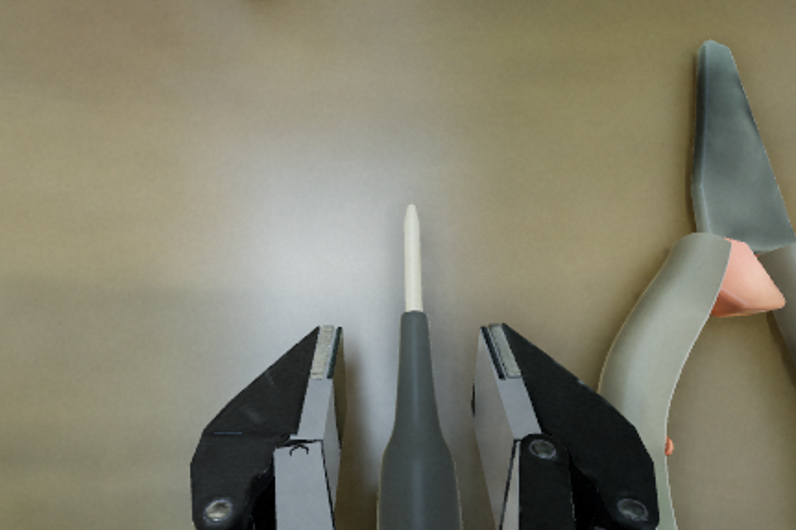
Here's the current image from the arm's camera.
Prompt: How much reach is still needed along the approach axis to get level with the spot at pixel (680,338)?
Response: Approximately 5mm.

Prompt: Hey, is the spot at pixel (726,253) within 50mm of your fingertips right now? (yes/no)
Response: No.

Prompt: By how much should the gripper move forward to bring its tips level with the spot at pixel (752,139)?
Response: Approximately 51mm.

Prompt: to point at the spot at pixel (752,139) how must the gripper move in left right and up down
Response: Right by 105mm, up by 49mm.

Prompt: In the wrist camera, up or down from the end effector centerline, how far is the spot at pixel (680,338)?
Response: Up by 7mm.

